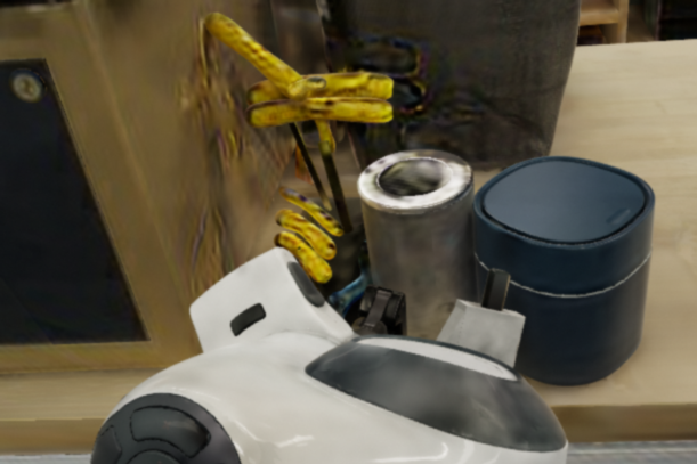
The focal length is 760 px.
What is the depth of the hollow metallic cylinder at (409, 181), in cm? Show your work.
Physical size ~ 9.5 cm
Opposite edges: (357, 181), (473, 181)
Apparent size = 473 - 357 = 116 px
Distance from the camera = focal length * physical size / apparent size = 760 * 9.5 / 116 = 62.2 cm
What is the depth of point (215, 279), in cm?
70.8
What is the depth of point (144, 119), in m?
0.576
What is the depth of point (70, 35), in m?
0.506
